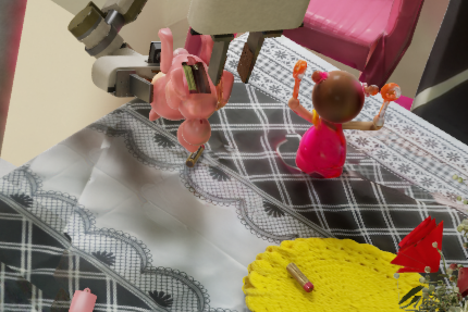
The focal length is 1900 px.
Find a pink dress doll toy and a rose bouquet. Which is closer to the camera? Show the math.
Pink dress doll toy: pixel (322, 147), depth ≈ 279.9 cm
Rose bouquet: pixel (419, 252), depth ≈ 244.7 cm
Comparison: 244.7 < 279.9
Closer to the camera: rose bouquet
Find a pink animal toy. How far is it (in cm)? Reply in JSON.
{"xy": [194, 110], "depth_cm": 249.5}
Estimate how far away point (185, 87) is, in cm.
250.4
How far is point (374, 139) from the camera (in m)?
2.924
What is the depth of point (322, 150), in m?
2.800
